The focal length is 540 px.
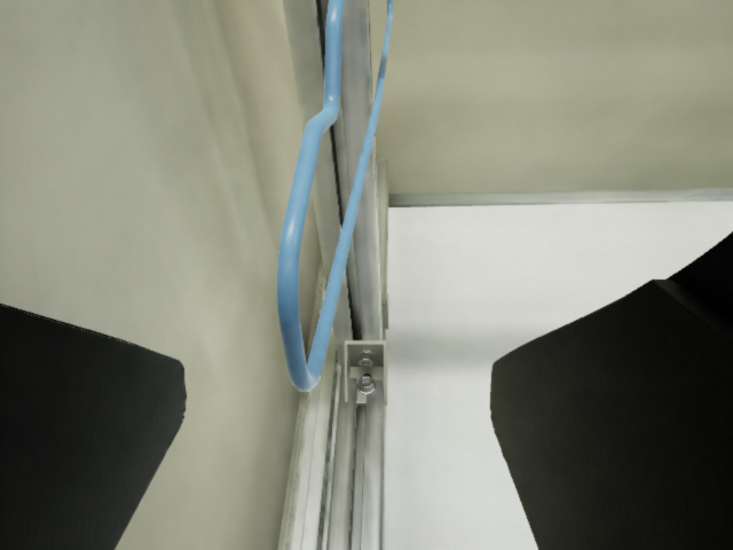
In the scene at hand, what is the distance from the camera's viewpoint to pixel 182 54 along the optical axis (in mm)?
268

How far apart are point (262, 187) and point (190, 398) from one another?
0.195m

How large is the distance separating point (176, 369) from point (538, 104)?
64.8 centimetres

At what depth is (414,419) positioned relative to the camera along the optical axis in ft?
1.604

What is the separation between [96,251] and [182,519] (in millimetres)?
145

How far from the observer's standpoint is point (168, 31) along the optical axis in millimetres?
252

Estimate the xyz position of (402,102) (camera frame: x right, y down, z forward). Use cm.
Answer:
(4.5, -21.3, 66.1)

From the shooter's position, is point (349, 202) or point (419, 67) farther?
point (419, 67)

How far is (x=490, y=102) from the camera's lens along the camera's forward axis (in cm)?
65.8

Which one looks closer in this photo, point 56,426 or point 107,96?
point 56,426

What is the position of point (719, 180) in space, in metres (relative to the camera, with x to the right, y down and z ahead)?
(0.480, -0.128, 0.727)

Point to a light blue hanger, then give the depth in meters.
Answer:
(306, 171), 0.104 meters

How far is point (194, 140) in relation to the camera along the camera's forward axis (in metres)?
0.281

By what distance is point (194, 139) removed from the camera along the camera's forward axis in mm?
281

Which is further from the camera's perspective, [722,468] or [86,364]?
[86,364]

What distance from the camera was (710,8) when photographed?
574 millimetres

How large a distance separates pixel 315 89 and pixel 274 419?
274mm

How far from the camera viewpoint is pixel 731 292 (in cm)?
4.2
